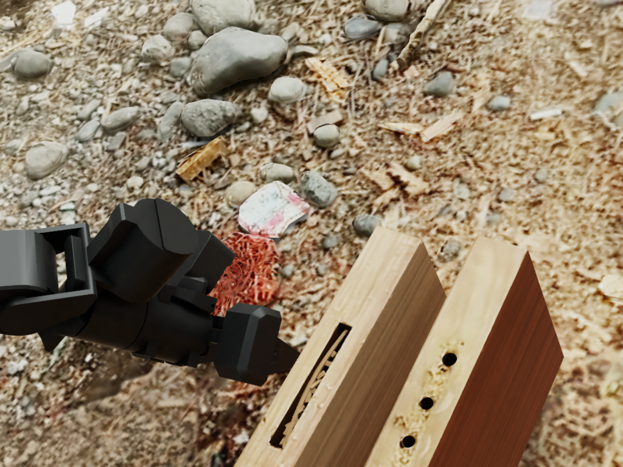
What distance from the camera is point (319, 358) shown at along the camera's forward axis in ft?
2.640

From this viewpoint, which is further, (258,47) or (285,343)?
(258,47)

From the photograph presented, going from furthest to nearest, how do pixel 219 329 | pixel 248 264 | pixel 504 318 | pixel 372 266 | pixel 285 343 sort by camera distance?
1. pixel 248 264
2. pixel 219 329
3. pixel 285 343
4. pixel 372 266
5. pixel 504 318

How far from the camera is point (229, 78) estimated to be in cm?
132.5

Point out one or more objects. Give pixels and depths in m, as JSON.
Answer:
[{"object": "pale wood stick", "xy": [426, 22], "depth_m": 1.282}, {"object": "large grey stone", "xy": [230, 47], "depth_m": 1.328}, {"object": "wood beam", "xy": [471, 380], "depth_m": 0.756}]

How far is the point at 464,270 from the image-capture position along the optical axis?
0.808 m

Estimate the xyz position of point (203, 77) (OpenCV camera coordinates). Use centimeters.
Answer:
(-13.2, -19.0, 132.4)

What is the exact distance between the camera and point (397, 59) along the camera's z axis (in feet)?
4.136

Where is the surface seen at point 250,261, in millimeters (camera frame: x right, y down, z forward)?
(-63, 30, 1138)

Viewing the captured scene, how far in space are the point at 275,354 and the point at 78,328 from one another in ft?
0.564

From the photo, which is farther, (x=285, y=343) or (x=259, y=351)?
(x=285, y=343)

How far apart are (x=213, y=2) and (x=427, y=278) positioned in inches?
27.10

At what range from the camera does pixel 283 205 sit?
117.2cm

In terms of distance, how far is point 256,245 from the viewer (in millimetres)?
1151

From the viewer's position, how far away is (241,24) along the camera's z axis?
1.395 m

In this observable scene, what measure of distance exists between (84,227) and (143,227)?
0.070 meters

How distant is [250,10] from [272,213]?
1.178 ft

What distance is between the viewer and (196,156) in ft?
4.168
